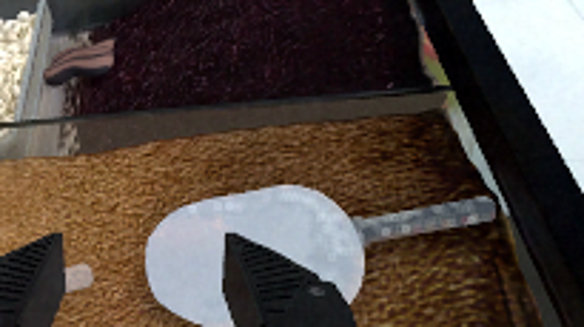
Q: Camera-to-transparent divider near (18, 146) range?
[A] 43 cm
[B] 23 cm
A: [A] 43 cm
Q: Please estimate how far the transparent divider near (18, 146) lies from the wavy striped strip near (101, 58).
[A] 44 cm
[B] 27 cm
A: [B] 27 cm
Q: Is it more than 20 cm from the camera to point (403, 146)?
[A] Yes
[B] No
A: [A] Yes
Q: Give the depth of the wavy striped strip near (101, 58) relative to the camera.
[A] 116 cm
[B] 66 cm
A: [B] 66 cm
